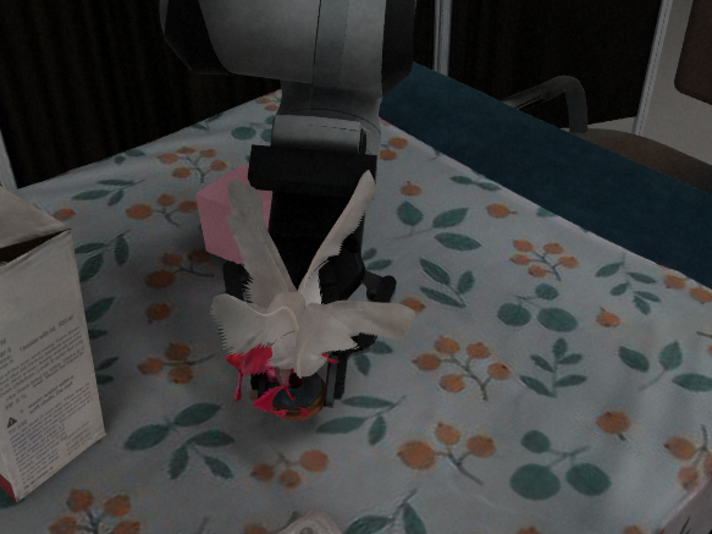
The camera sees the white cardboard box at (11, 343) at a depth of 22.1 in.
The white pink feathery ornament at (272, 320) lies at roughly 22.9 in from the camera.
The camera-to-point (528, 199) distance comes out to 37.0 in.
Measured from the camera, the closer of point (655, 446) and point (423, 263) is point (655, 446).
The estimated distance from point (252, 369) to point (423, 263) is 11.0 in.
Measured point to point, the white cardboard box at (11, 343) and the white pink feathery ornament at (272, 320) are 6.6 in apart.
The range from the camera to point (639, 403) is 27.6 in.
